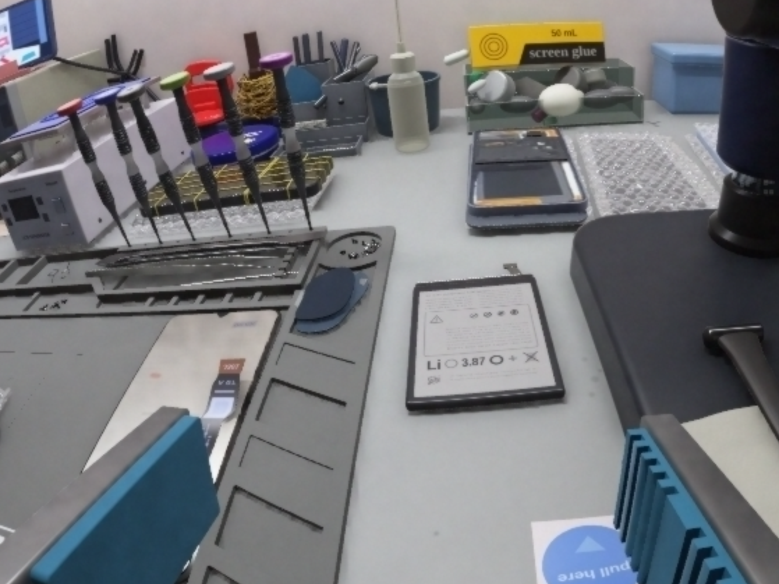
What is the forward (approach-axis) distance from the jaw tips to the open phone at pixel [512, 187]?
A: 151.9cm B: 28.7cm C: 87.1cm D: 50.0cm
B
What is the forward (approach-axis) distance from the jaw tips to the squeeze bottle?
A: 38.5cm B: 56.6cm
A
What is the forward (approach-axis) distance from the jaw tips to the purple-capped screwdriver at pixel [275, 64]?
A: 31.7cm B: 49.3cm C: 20.4cm
C
